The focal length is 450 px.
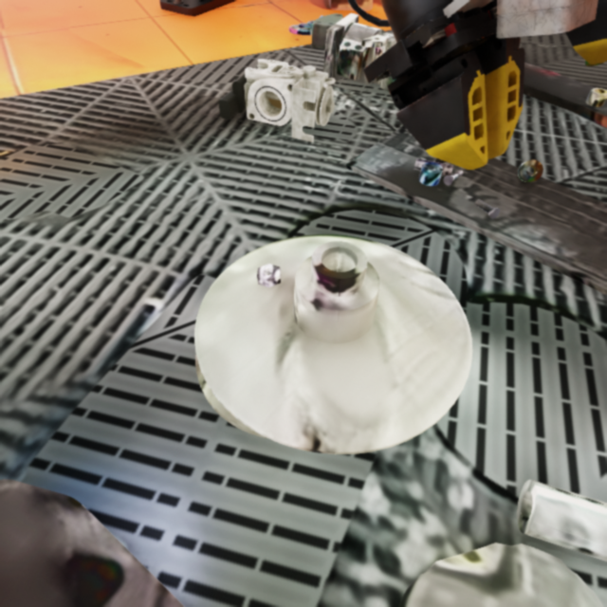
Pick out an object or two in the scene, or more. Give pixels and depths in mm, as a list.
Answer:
- steel bushing (566, 522): 194 mm
- round pulley assembly (366, 377): 200 mm
- shiny blue hardware (433, 176): 386 mm

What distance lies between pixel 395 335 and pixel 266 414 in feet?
0.23

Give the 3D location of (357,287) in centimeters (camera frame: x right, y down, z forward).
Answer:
(2.3, -0.7, 19.5)

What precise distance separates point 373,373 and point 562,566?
0.12 m

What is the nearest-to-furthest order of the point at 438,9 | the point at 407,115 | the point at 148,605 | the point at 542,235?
the point at 148,605
the point at 438,9
the point at 407,115
the point at 542,235

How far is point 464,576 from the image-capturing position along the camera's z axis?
0.609 feet

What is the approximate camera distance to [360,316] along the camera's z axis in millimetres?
198

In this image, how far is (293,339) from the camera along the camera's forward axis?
0.693 feet

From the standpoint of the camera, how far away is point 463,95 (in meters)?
0.29

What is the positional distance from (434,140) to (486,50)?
0.07 m

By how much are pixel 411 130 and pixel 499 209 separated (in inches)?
3.81

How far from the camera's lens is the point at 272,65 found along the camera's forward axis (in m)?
0.46

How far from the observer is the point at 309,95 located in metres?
0.42

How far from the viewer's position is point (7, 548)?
181 millimetres

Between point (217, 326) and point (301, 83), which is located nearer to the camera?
point (217, 326)

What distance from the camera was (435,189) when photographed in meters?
0.39

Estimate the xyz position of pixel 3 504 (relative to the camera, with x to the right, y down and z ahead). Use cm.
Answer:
(-12.7, 8.5, 19.2)
